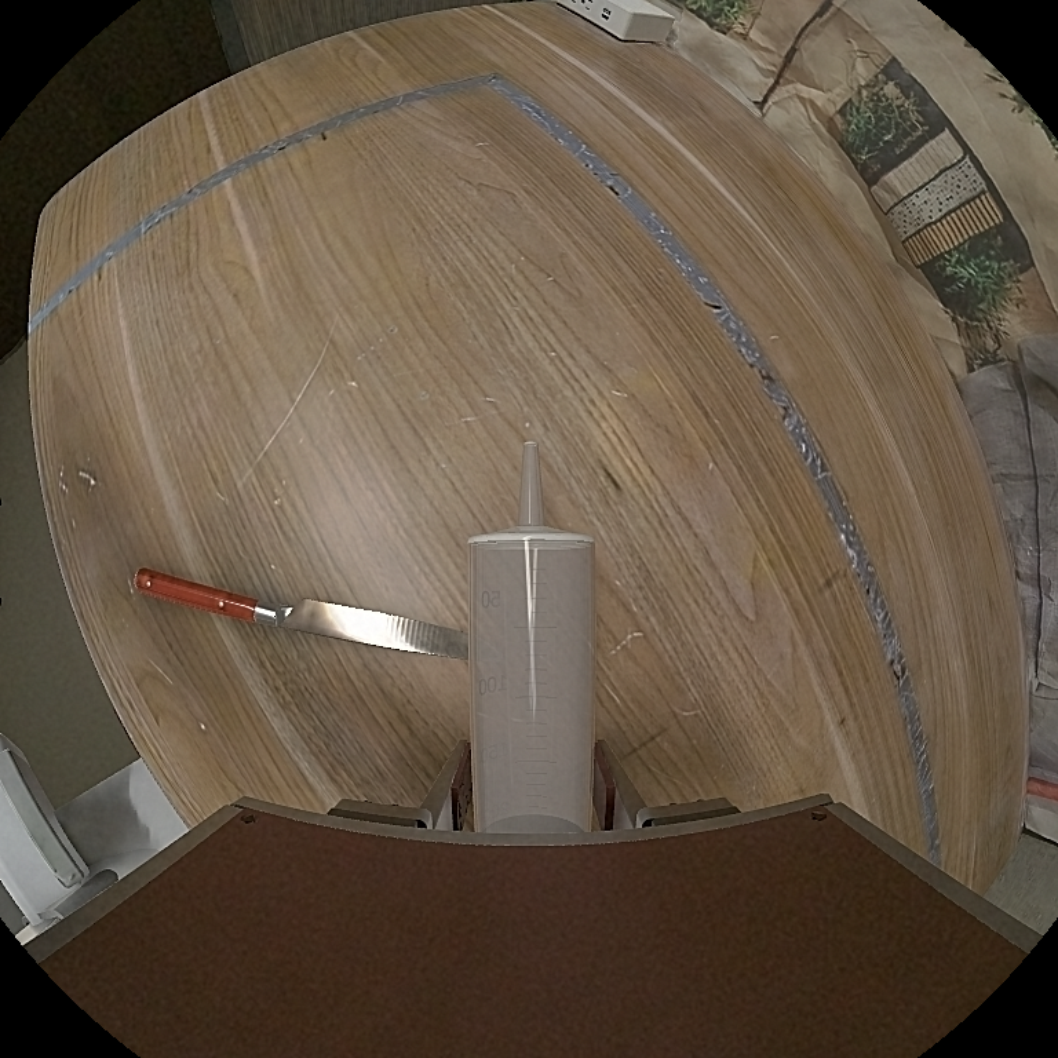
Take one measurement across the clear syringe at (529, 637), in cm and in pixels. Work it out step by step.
Physical size ~ 4.5 cm
Endpoints: (468, 637), (596, 637)
Apparent size = 596 - 468 = 128 px
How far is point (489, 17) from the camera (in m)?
0.28
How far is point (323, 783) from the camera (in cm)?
19.9
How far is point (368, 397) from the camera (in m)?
0.22
